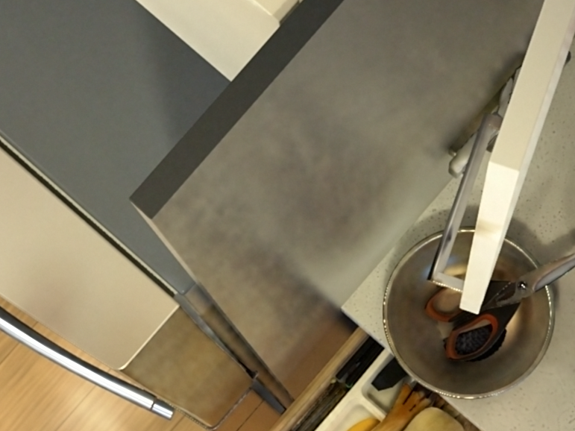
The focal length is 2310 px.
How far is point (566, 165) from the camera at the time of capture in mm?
2736

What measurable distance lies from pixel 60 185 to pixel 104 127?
0.060 metres

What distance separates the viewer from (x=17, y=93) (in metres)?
1.916

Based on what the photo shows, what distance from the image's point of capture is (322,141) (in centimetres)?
170.5

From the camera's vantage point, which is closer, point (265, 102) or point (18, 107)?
point (265, 102)

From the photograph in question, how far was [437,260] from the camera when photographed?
218.1 centimetres

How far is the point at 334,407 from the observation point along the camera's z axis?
9.407 feet

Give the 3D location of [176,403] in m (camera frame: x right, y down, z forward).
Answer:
(-0.112, 0.189, 2.321)

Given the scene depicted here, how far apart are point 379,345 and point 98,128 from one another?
3.266ft

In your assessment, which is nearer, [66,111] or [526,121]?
[526,121]

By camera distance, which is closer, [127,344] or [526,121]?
[526,121]

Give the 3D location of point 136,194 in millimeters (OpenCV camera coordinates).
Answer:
(-89, -13, 1370)

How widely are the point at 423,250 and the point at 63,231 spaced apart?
85.0 cm

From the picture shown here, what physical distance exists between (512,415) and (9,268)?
963mm

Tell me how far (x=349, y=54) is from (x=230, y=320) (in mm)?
508

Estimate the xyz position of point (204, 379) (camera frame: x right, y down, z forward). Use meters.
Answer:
(-0.084, 0.168, 2.356)

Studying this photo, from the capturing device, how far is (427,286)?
271.6 centimetres

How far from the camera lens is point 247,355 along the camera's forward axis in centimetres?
256.0

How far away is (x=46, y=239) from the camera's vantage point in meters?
1.894

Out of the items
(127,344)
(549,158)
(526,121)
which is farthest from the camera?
(549,158)

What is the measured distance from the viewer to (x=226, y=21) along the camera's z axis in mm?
1562

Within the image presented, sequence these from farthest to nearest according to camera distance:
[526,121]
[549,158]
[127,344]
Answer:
[549,158] → [127,344] → [526,121]

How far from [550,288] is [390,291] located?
0.602 ft
